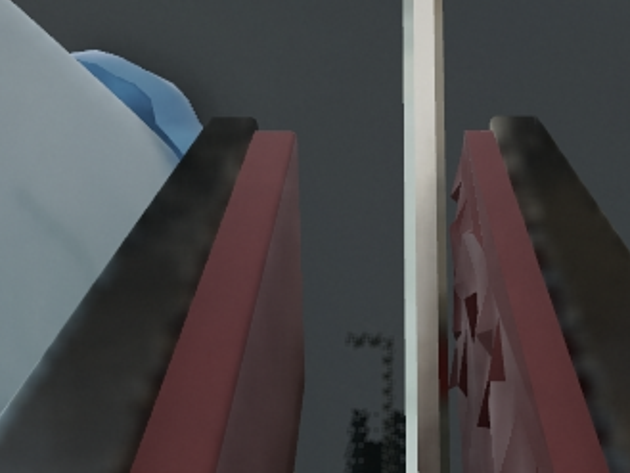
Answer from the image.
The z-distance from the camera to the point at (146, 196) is 246 mm.
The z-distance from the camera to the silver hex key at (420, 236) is 83 mm.
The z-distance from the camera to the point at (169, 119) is 278 mm.
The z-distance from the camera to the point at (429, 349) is 82 mm.
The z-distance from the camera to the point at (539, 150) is 68 mm.
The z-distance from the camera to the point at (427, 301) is 82 mm.
